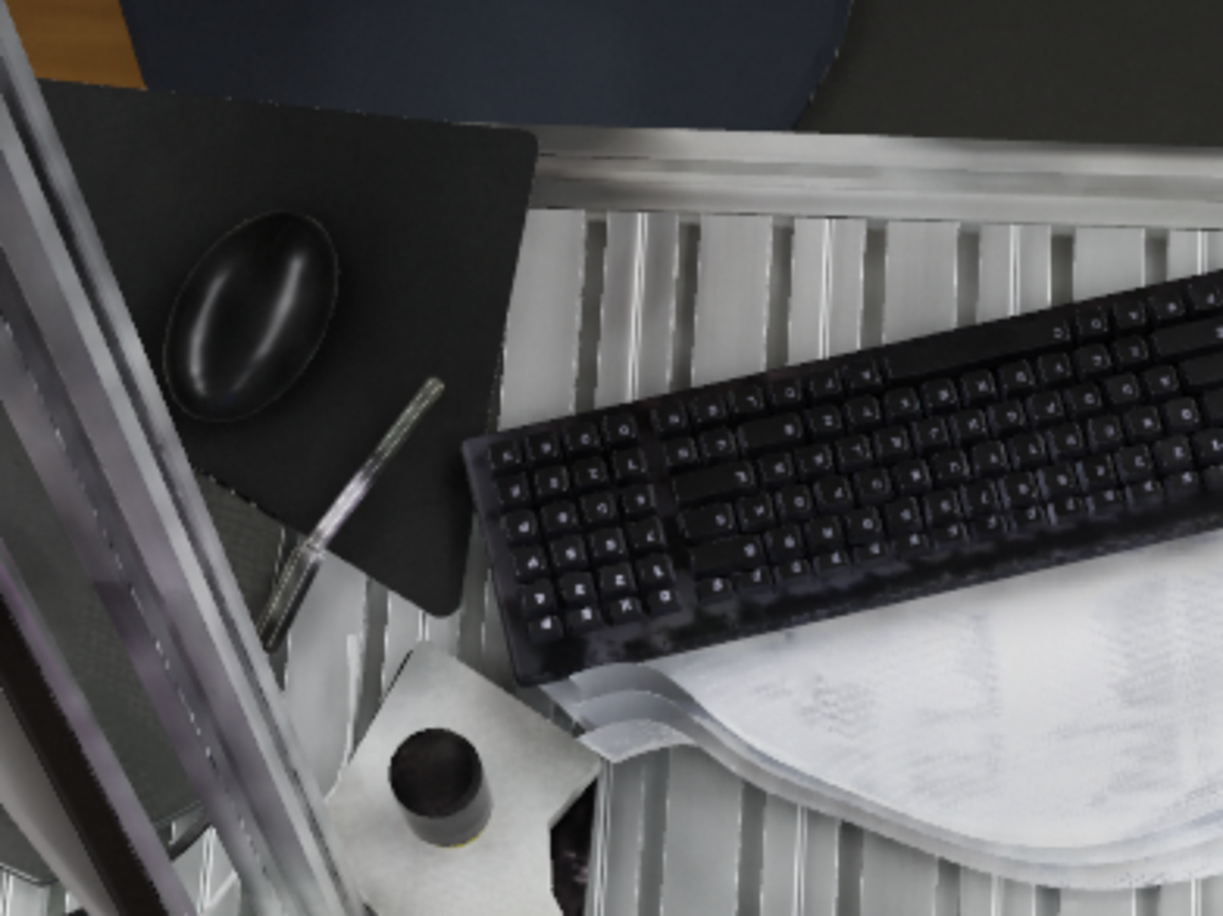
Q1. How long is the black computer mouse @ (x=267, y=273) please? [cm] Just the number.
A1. 10

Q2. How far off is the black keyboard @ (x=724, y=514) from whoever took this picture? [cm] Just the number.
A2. 163

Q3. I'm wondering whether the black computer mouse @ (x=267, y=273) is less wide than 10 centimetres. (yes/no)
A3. yes

